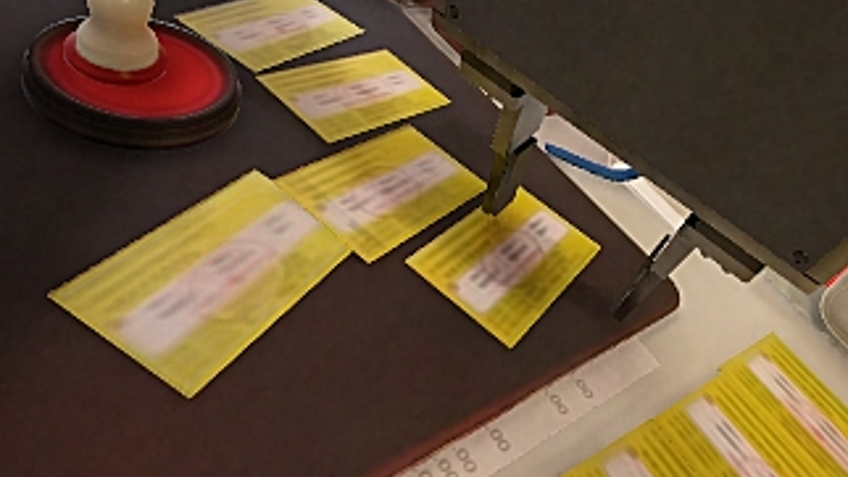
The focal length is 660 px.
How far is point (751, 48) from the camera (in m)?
0.162
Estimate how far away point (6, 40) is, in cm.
27.0
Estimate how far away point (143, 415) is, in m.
0.181
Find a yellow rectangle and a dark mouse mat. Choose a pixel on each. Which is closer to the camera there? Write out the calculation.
Yellow rectangle: pixel (525, 264), depth ≈ 28.8 cm
Dark mouse mat: pixel (25, 412), depth ≈ 17.0 cm
Comparison: 17.0 < 28.8
Closer to the camera: dark mouse mat
